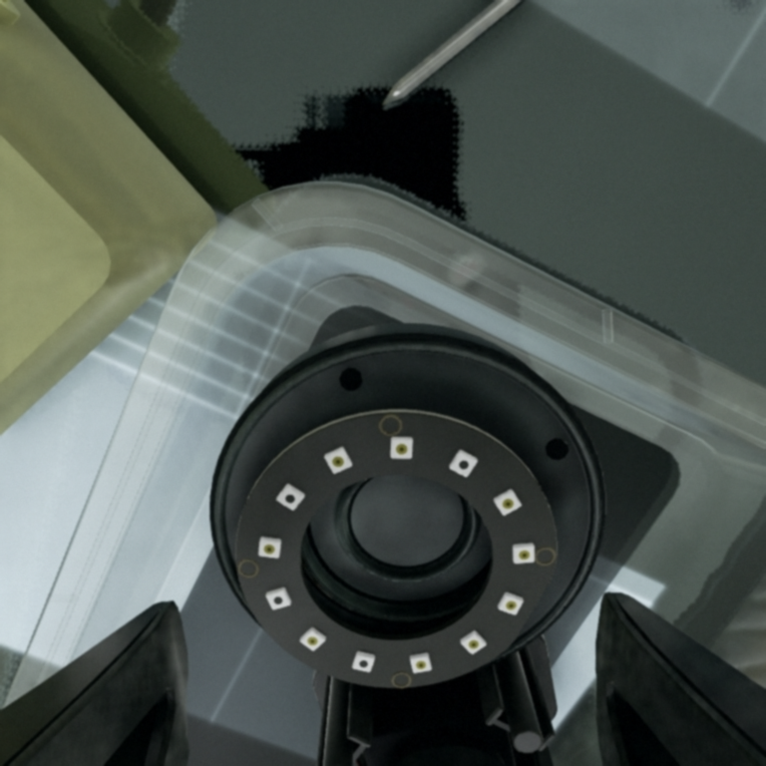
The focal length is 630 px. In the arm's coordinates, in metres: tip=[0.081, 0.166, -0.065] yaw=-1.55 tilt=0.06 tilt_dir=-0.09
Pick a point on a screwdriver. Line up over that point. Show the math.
Screwdriver: pixel (459, 40)
Going straight down, the gripper lands at: (383, 535)
Offset right in the picture ≈ 0.016 m
Offset up in the picture ≈ 0.086 m
Picture right, in the arm's axes = (cos(yaw), sin(yaw)) = (cos(-1.55), sin(-1.55)) = (0.021, -1.000)
Picture up, in the arm's axes = (-sin(yaw), cos(yaw)) = (1.000, 0.021)
Move = offset right × picture right + offset up × picture up = 0.016 × (0.021, -1.000) + 0.086 × (1.000, 0.021) = (0.086, -0.014) m
New position = tip + move = (0.081, 0.166) + (0.086, -0.014) = (0.167, 0.152) m
Distance to move = √(0.086² + (-0.014)²) = 0.087 m
Already lined up (within 0.02 m)? 0.087 ≥ 0.02, so no
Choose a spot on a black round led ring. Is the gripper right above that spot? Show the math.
Black round led ring: pixel (316, 463)
Going straight down, the gripper lands at: (383, 535)
Offset right in the picture ≈ -0.011 m
Offset up in the picture ≈ 0.019 m
Picture right, in the arm's axes = (cos(yaw), sin(yaw)) = (cos(-1.55), sin(-1.55)) = (0.021, -1.000)
Picture up, in the arm's axes = (-sin(yaw), cos(yaw)) = (1.000, 0.021)
Move = offset right × picture right + offset up × picture up = -0.011 × (0.021, -1.000) + 0.019 × (1.000, 0.021) = (0.019, 0.011) m
New position = tip + move = (0.081, 0.166) + (0.019, 0.011) = (0.100, 0.177) m
Distance to move = √(0.019² + 0.011²) = 0.022 m
Lined up (within 0.02 m)? 0.022 ≥ 0.02, so no
